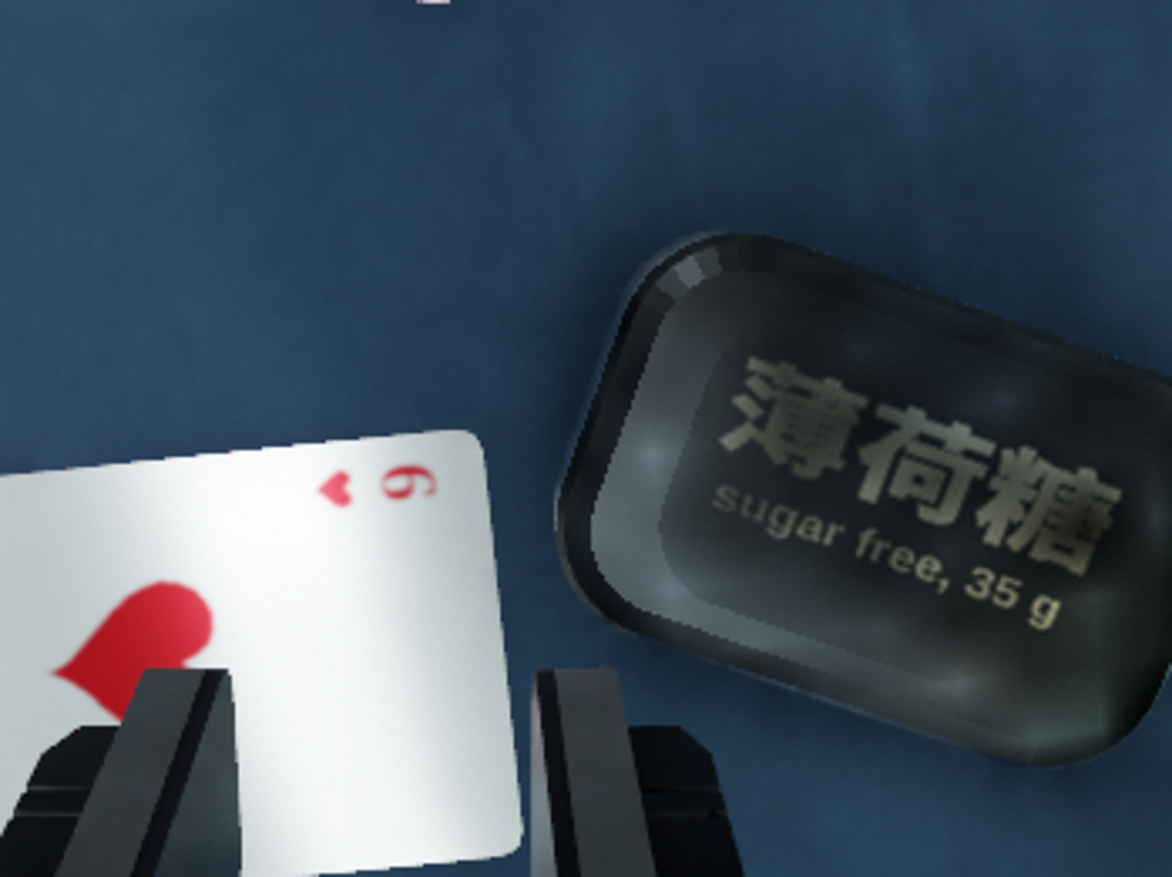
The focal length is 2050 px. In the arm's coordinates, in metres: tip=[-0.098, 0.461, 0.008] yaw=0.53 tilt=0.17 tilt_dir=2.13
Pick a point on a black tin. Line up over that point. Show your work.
Black tin: pixel (891, 515)
Spot straight below the gripper: (424, 567)
Offset right in the image ≈ 0.054 m
Offset up in the image ≈ 0.011 m
Image right, in the arm's axes = (cos(yaw), sin(yaw)) = (cos(0.53), sin(0.53)) = (0.863, 0.506)
Image up, in the arm's axes = (-sin(yaw), cos(yaw)) = (-0.506, 0.863)
Move = offset right * image right + offset up * image up = 0.054 * (0.863, 0.506) + 0.011 * (-0.506, 0.863) = (0.041, 0.037) m
Goal = tip + move = (-0.098, 0.461) + (0.041, 0.037) = (-0.057, 0.498) m
Distance to move = sqrt(0.041^2 + 0.037^2) = 0.055 m
Lined up already (within 0.02 m)? 0.055 >= 0.02, so no
